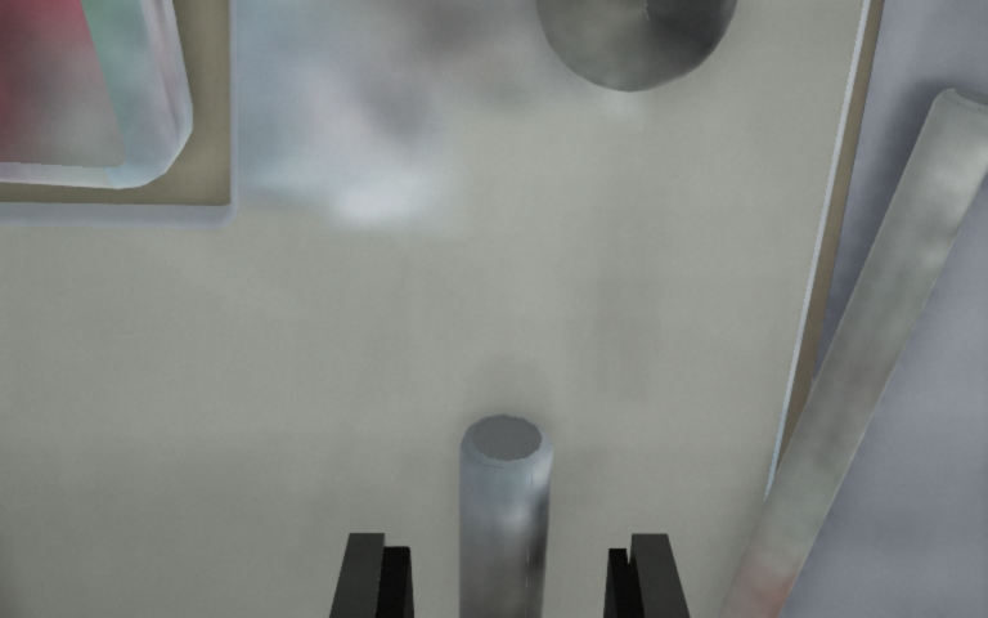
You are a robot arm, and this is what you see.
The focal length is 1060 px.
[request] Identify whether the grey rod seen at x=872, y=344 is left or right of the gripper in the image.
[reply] Easy: right.
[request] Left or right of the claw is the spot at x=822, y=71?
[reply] Confirmed: right.
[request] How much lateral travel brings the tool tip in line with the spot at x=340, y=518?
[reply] 2.3 cm left, approximately.
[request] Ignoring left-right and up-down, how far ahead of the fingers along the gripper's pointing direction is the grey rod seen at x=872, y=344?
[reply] Approximately 1.5 cm.
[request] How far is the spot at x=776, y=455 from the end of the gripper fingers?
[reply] 4.3 cm, roughly.
